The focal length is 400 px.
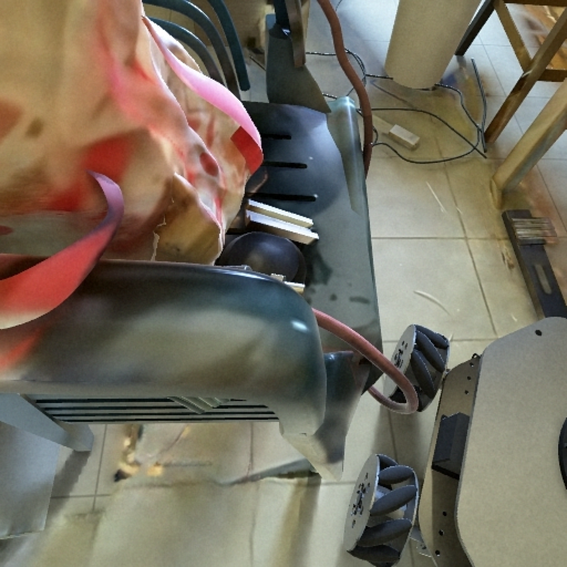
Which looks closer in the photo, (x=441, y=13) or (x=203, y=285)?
(x=203, y=285)

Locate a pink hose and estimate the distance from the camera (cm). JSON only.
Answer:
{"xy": [411, 395], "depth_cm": 43.1}

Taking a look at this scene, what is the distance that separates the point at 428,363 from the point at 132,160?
78.6 centimetres

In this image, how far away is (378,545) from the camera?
70.4 centimetres

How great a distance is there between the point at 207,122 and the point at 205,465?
762 millimetres

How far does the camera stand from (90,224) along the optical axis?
0.25m

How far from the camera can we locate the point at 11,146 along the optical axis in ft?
0.66

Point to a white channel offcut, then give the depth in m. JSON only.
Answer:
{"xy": [258, 212], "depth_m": 0.461}

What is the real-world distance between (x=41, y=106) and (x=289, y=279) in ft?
0.83

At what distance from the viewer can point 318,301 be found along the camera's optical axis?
421 mm

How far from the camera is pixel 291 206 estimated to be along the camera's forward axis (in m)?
0.49

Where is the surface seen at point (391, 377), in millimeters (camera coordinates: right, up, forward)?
(107, -93, 400)

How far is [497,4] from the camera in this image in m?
1.43

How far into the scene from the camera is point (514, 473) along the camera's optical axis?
2.022 ft

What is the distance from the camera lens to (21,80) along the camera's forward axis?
19.1 centimetres

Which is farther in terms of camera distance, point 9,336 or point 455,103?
point 455,103

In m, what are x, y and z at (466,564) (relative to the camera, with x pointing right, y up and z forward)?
(0.314, -0.480, 0.691)

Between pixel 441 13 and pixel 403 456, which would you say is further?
pixel 441 13

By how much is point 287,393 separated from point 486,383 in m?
0.58

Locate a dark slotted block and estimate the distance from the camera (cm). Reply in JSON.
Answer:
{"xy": [531, 236], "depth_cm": 119.3}
